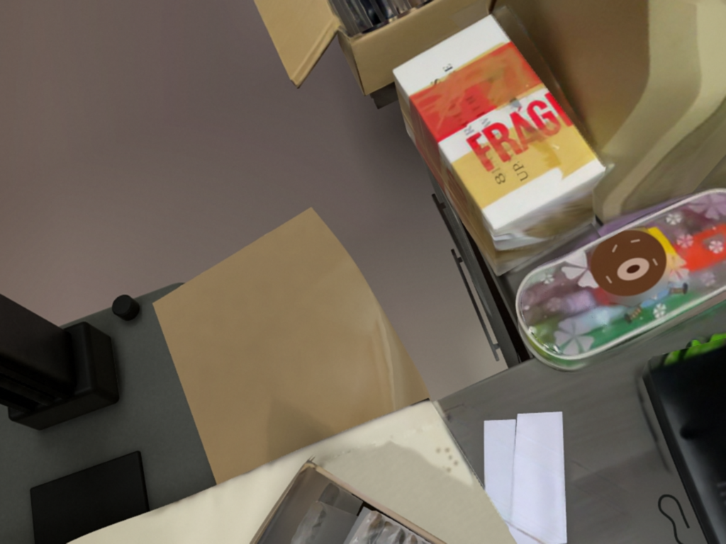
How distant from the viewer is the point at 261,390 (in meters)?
1.068

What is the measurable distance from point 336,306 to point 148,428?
0.468m

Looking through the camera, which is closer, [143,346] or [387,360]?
[387,360]

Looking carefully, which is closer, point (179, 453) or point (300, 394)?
point (300, 394)

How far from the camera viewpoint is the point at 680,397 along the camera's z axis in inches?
24.55

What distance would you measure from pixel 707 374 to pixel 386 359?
477 mm

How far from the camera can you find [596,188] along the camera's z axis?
65.4cm

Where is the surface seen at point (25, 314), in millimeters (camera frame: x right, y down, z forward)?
(-508, 64, 1248)

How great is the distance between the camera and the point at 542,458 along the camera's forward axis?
0.664m

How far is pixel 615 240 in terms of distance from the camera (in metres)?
0.668

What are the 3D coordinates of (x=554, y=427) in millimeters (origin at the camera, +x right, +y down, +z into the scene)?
(155, 126, 671)

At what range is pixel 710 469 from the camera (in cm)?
59.9

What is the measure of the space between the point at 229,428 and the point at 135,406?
0.385 meters

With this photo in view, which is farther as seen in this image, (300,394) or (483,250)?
(300,394)

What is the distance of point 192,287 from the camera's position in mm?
1154

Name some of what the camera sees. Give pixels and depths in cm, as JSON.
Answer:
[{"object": "folded white paper", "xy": [512, 488], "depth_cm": 66.1}, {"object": "clear pencil case", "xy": [652, 270], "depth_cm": 65.5}]

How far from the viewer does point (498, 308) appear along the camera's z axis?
0.762 meters

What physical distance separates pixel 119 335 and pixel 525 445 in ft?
3.120
